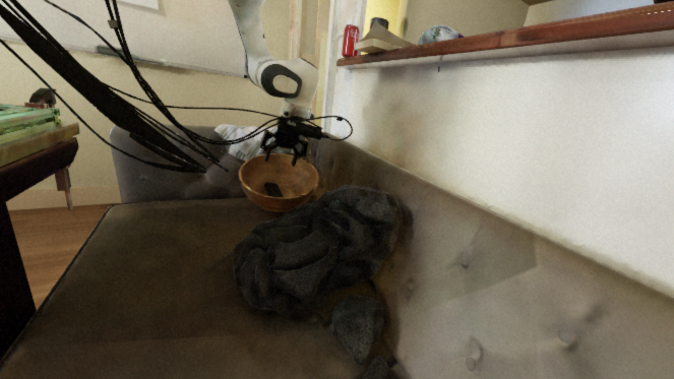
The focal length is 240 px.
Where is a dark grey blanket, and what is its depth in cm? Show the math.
Location: (283, 277)
Edges: (239, 286), (400, 215)
Apparent size = √((400 − 239)² + (286 − 215)²) = 176 px
True size ≈ 35.4 cm
Depth = focal length × true size ÷ apparent size = 240 × 35.4 ÷ 176 = 48.3 cm
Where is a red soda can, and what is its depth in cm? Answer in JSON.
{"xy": [350, 39], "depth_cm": 100.0}
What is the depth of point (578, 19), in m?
0.370
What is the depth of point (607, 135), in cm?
40.1
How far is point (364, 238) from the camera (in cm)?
49.2
